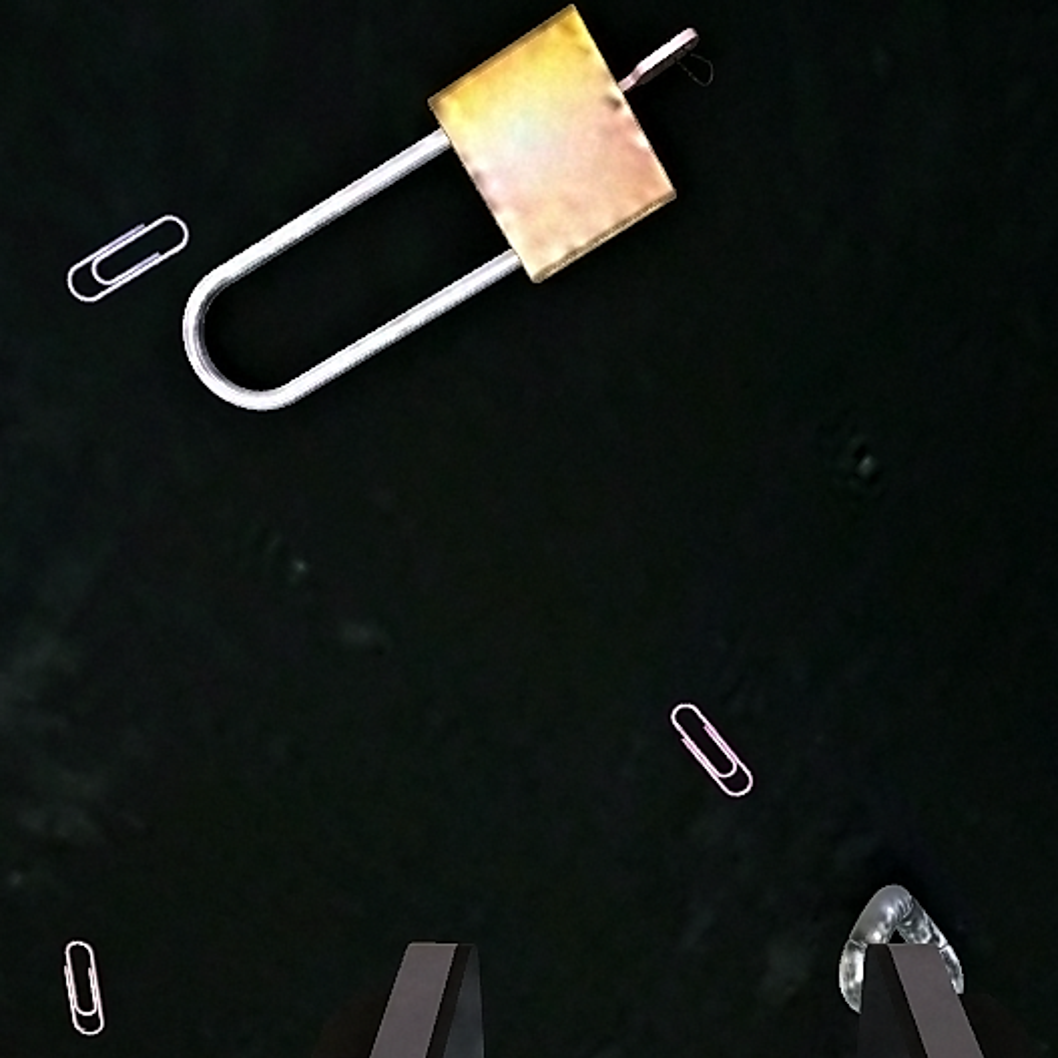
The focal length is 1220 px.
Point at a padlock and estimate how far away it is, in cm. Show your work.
Location: (531, 101)
Opposite edges: (202, 381), (694, 53)
Apparent size = √((694 - 202)² + (381 - 53)²) = 591 px
True size ≈ 11.7 cm
Distance from the camera = focal length · true size / apparent size = 1220 · 11.7 / 591 = 24.2 cm
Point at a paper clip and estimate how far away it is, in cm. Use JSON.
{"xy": [117, 245], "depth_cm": 24.4}
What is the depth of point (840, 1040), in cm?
31.6
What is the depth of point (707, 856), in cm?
29.6
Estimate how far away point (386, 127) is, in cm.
23.9
